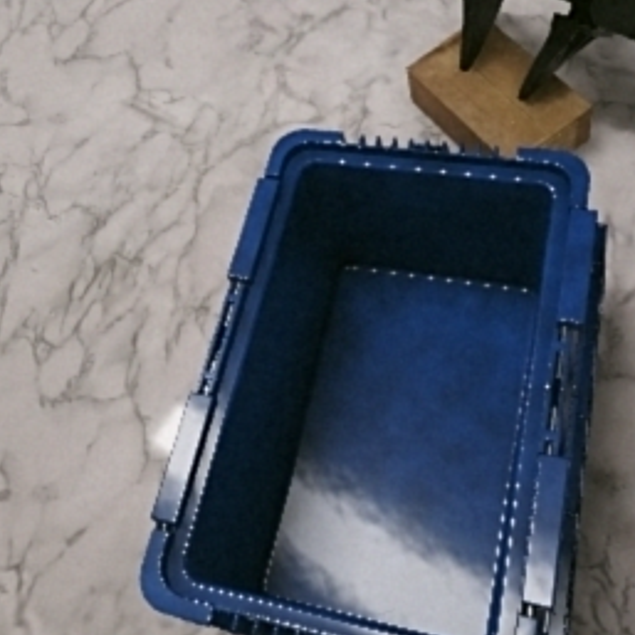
the point at x=450, y=105 or the point at x=203, y=517 nearer to camera

The point at x=203, y=517.

Estimate the distance between the camera and the blue storage crate located at x=317, y=438.

Approx. 0.614 m.

What's the distance between the blue storage crate located at x=317, y=438 and the point at x=228, y=198?

Approx. 0.224 m.

Could you figure out which of the point at x=235, y=473 and the point at x=132, y=201 is farther away?

The point at x=132, y=201.

Please tell me the depth of the point at x=399, y=310 as seen from the camera.

Approx. 0.641 m.

Any idea how far the point at x=258, y=581 is from the point at x=399, y=310?

Approx. 0.211 m.

Is the point at x=258, y=581 farther from the camera than the point at x=228, y=198, or is it the other way around?

The point at x=228, y=198.

